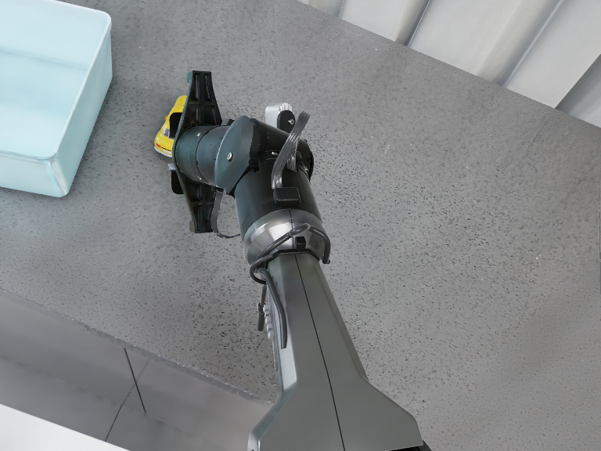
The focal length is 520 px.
The spot at (66, 64) lies at roughly 75.2 centimeters from the camera.
The real-world distance between the spot at (510, 376) and the spot at (66, 64) is approximately 74.5 centimeters.
The 3D distance between the spot at (224, 36) and the spot at (72, 170) comes to 34.8 centimeters.
The scene depth at the spot at (510, 376) is 66.6 centimeters.
